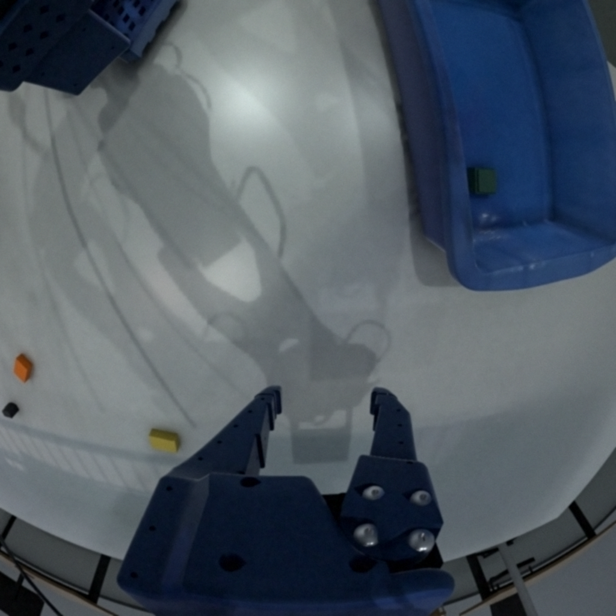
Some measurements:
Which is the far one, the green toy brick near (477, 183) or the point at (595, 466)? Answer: point at (595, 466)
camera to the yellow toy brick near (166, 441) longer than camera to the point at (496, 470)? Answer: no
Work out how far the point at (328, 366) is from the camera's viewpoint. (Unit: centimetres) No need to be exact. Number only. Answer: 21
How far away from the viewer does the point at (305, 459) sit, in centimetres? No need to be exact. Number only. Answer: 24
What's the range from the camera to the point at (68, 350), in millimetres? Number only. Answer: 191
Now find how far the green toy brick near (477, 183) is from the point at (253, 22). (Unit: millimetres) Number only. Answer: 161
